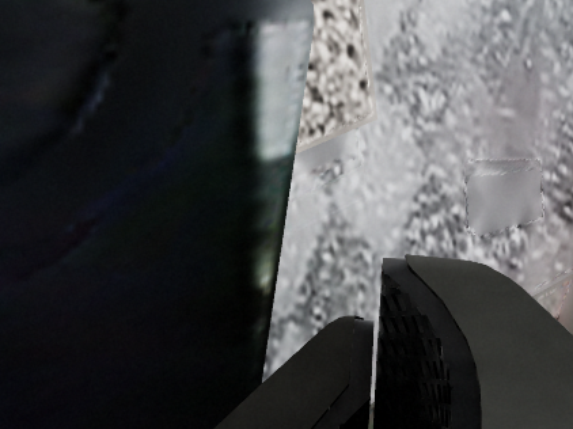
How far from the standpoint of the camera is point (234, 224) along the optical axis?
0.645 ft

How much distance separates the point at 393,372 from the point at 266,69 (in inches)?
3.77

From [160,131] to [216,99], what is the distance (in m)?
0.013

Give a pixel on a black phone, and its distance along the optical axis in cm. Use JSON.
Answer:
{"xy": [57, 152], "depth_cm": 16.0}

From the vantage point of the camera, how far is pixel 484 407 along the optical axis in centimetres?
8.2

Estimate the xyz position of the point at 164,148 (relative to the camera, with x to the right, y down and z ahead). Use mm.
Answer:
(-21, -12, 176)

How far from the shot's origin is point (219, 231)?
19.4 centimetres

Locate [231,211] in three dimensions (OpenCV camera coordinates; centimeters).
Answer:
(-1.1, -0.1, 19.4)

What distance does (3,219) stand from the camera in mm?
159

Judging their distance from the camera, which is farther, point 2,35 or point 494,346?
point 2,35

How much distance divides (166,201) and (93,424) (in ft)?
0.158

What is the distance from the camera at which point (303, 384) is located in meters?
0.108

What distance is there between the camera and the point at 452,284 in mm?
93

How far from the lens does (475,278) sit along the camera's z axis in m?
0.094

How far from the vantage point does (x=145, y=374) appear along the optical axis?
7.79 inches
